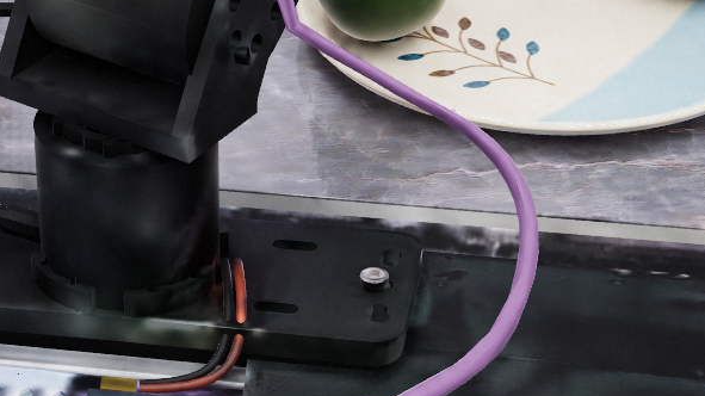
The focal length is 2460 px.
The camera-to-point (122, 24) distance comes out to 79.4 centimeters.
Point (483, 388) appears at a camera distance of 82.5 centimeters.
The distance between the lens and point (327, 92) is 99.6 centimeters.
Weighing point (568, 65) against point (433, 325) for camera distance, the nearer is point (433, 325).
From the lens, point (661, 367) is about 83.8 centimeters away.
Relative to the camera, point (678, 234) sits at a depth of 91.8 centimeters.
